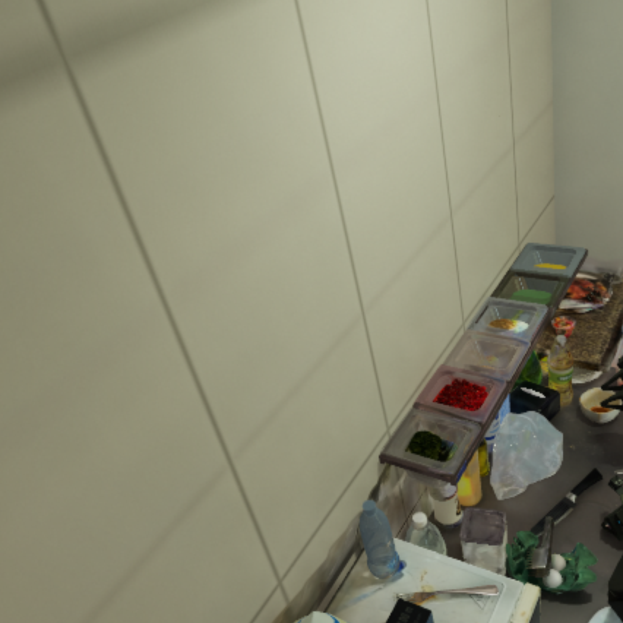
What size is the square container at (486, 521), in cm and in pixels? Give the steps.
Actual size ≈ 10.4 cm
Opposite edges: (462, 523), (504, 528)
Apparent size = √((504 − 462)² + (528 − 523)²) = 42 px
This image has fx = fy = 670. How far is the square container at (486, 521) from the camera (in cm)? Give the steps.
Distance = focal length × actual size / apparent size = 670 × 10.4 / 42 = 165.9 cm
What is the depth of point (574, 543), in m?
1.742
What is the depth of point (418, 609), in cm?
128.3
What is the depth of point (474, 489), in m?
1.866
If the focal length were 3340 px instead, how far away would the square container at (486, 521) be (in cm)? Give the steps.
Distance = focal length × actual size / apparent size = 3340 × 10.4 / 42 = 827.0 cm
